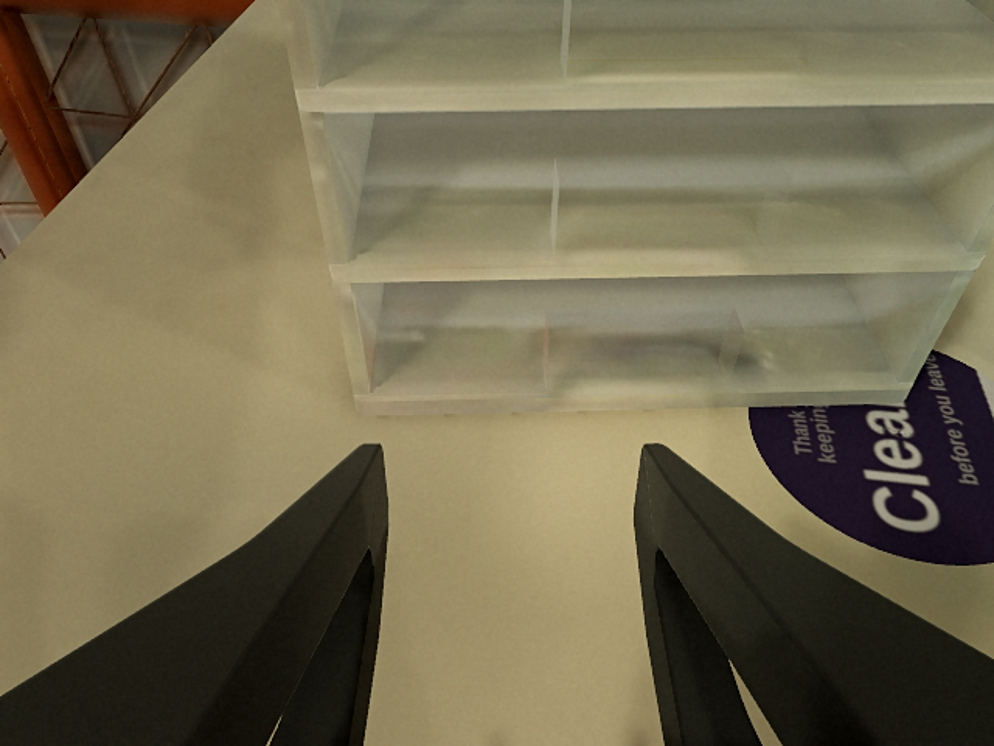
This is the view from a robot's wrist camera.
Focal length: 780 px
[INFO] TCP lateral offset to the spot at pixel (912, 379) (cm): 16.8 right
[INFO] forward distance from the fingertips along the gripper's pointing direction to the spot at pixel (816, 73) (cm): 15.6
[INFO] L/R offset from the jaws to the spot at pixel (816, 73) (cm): 9.2 right
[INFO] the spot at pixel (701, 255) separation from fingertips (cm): 18.3
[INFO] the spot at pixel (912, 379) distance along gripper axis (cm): 18.0
